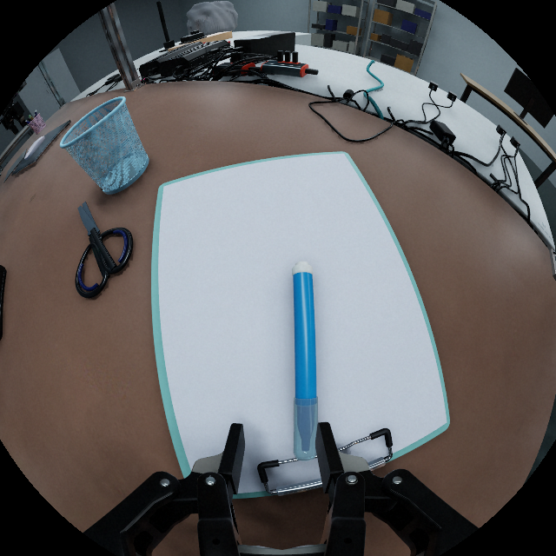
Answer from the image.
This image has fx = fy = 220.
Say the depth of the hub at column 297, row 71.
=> About 34.0 centimeters.
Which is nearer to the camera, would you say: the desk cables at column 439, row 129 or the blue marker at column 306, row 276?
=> The blue marker sits closer.
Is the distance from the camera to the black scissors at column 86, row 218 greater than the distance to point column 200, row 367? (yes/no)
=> yes
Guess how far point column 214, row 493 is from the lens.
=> Approximately 5.3 centimeters.
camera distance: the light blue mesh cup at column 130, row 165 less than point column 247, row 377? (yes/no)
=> no
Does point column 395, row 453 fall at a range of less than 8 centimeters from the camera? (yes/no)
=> no
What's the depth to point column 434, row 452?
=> Close to 11.6 centimeters.
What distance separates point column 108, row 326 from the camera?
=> The depth is 16.0 centimeters.
